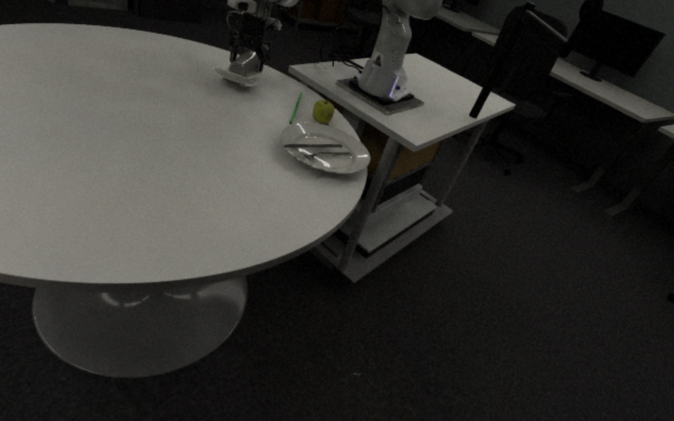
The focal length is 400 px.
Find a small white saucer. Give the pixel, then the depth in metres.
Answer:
[225, 77], 1.253 metres

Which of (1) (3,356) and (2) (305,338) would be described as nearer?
(1) (3,356)

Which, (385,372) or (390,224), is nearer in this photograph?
(385,372)

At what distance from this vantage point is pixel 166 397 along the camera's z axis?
121.8 cm

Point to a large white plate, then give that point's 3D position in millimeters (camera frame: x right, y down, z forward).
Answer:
[360, 158], at (66, -146, 1131)

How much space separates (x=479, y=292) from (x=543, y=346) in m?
0.358

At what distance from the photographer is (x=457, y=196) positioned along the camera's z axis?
8.865 feet

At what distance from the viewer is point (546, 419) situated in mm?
1534

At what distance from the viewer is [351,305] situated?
1.700m

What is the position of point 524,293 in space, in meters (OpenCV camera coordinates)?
(0.977, 0.430, 2.097)

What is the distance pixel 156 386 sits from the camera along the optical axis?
48.56 inches

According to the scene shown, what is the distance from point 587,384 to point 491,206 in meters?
1.258

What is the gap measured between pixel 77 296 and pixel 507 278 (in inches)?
76.87

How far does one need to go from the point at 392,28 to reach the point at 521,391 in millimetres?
1454

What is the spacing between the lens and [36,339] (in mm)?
1245

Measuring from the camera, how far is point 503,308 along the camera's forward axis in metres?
1.956

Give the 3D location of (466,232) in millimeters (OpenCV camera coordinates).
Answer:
(763, 128, 2389)

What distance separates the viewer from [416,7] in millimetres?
1232
